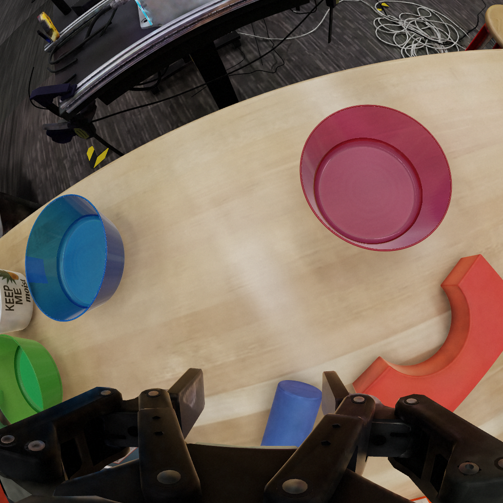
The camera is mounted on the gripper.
Operator: Estimate the camera's range to the blue bowl at column 77, row 269. I need it in centimetres. Leave out the unit.
Robot: 27.0
Operator: Across and up/down, how far is the blue bowl at column 77, row 269 from where the TCP is pointing? I need it in centimetres. Leave out the unit. Count right and up as positive.
Robot: [-20.7, 5.9]
Operator: How far is the fingertip position from the magenta bowl at column 376, row 196? I need it in centimetres. Leave out the unit.
Robot: 18.3
Operator: From what the wrist cam shows, up or down to be dead-on the green bowl at column 45, row 380?
Robot: down
Operator: Give the horizontal offset in the image from the fingertips to the red arch block at column 480, row 291. I need it in centimetres. Leave out the unit. Use signs: + is right.
Robot: 16.9
Operator: How far ahead of the fingertips, along the gripper's axis, is the white round container at column 11, row 311? I need it in centimetres. Leave out the unit.
Robot: 9.1
Operator: Does the TCP fall short of the green bowl at column 45, row 380 after 5.4 centimeters along its heading? True or false?
Robot: true
